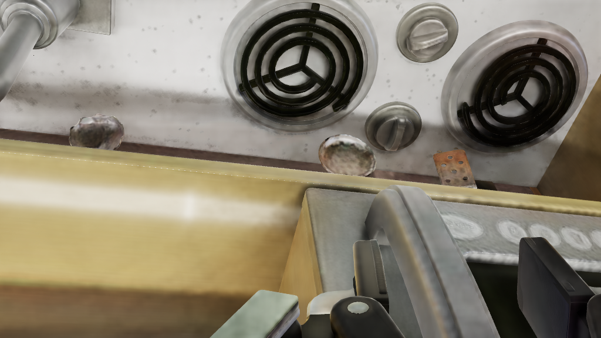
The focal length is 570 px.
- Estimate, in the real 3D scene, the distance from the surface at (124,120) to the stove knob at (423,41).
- about 10.5 inches
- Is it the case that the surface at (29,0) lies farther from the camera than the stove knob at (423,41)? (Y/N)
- N
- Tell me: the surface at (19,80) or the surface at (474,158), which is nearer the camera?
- the surface at (19,80)
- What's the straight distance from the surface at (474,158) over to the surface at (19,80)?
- about 16.7 inches
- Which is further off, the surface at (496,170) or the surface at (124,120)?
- the surface at (496,170)
